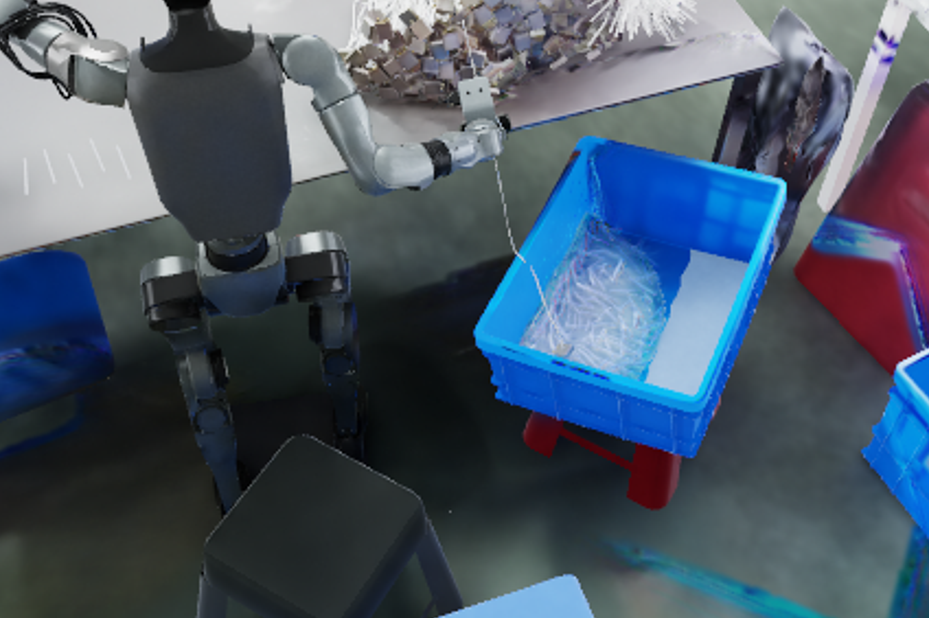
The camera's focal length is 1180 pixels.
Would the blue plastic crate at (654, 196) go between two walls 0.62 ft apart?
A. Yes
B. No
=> B.
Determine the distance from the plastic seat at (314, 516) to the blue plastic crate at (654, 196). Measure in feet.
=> 3 ft
